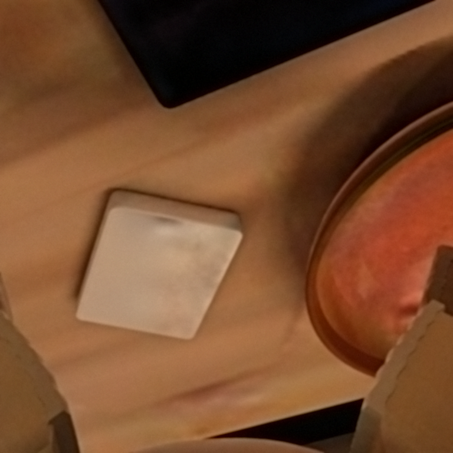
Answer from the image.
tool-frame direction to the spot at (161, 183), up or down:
Down
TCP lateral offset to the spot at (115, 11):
Left 4.1 cm
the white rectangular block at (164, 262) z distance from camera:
29.3 cm
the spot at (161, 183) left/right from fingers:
Left 3.4 cm
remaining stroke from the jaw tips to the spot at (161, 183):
9.9 cm
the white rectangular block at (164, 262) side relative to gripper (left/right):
Left
